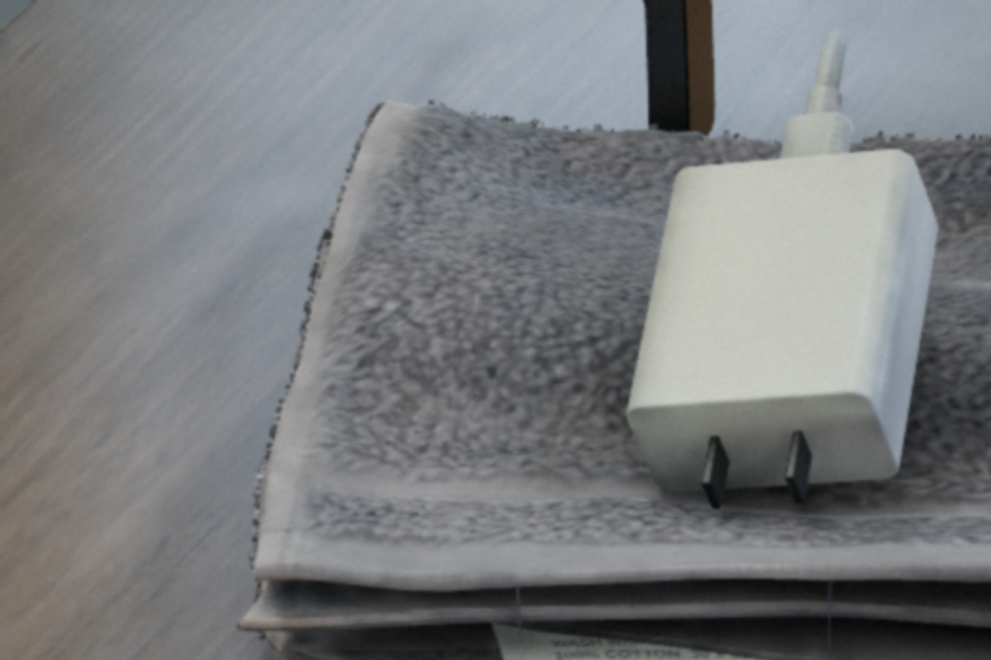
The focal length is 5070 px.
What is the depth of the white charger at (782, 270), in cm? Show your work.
Physical size ≈ 4.0 cm
Edges: (660, 250), (926, 295)
Apparent size = √((926 − 660)² + (295 − 250)²) = 270 px
Distance = focal length × physical size ÷ apparent size = 5070 × 4.0 ÷ 270 = 75.1 cm
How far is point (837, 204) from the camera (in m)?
0.745
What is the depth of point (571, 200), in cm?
82.8
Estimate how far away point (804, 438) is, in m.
0.729
